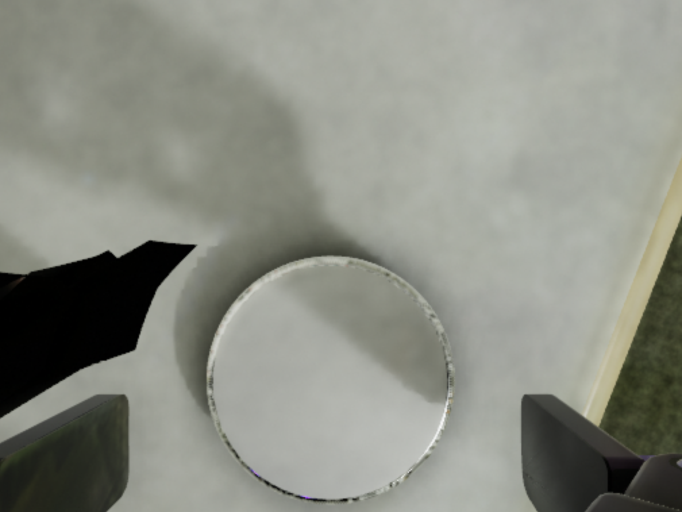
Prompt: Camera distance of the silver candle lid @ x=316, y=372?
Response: 12.0 cm

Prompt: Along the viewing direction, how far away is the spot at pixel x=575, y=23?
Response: 13.0 cm

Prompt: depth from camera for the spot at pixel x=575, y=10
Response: 13.0 cm

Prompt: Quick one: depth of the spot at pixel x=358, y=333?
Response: 11.9 cm

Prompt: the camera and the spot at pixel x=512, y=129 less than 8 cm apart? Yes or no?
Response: No

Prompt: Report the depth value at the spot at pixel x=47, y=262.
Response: 13.7 cm

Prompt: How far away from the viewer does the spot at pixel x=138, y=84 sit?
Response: 13.6 cm

